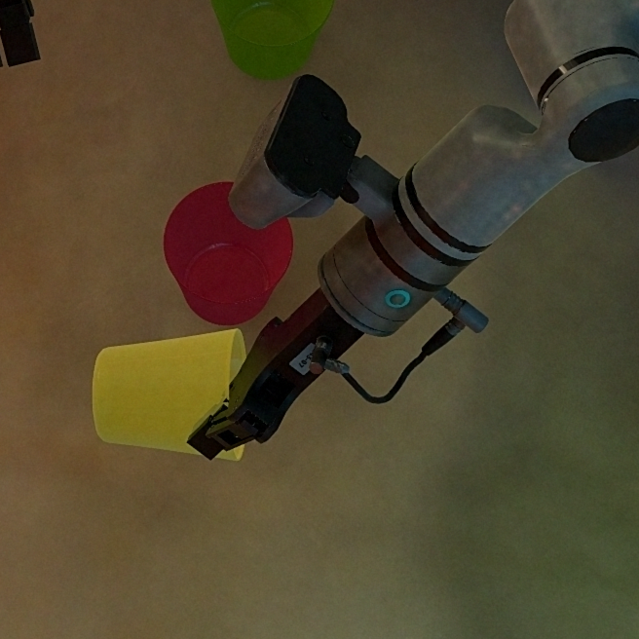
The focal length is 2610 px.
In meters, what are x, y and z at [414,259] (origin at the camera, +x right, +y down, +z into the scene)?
(0.049, -0.031, 1.341)

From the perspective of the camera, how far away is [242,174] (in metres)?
1.322

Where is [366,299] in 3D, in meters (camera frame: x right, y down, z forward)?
(0.025, -0.010, 1.362)

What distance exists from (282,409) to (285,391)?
15 millimetres

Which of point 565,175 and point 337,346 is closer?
point 565,175

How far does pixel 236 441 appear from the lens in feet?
4.702

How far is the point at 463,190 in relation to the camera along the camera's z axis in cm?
131.3

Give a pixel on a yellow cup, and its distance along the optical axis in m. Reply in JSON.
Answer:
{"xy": [133, 377], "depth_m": 1.474}

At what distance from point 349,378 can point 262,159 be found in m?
0.141

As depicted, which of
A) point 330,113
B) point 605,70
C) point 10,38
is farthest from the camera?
point 10,38

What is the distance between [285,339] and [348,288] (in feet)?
0.206

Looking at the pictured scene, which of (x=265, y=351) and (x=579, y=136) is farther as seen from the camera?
(x=265, y=351)

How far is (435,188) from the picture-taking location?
1322 mm

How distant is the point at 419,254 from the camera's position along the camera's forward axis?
1.339 m

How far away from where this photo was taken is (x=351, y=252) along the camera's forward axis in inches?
53.64

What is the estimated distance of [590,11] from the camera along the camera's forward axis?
1276mm

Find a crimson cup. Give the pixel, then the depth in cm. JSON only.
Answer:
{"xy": [225, 278], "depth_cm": 160.1}

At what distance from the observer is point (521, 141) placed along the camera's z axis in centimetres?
129.1

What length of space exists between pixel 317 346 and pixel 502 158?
0.156 meters
